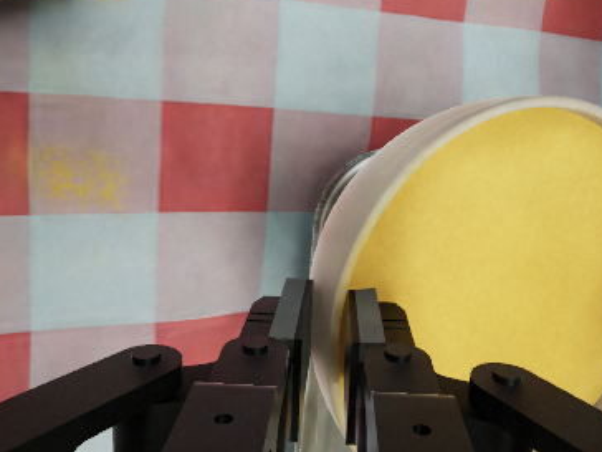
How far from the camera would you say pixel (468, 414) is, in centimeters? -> 10.5 cm
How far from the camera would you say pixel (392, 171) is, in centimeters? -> 14.3 cm
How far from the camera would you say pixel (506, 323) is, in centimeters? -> 17.5 cm
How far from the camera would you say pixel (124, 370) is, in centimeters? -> 10.6 cm
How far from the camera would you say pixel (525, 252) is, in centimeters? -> 16.9 cm
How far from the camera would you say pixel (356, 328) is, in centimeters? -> 12.7 cm
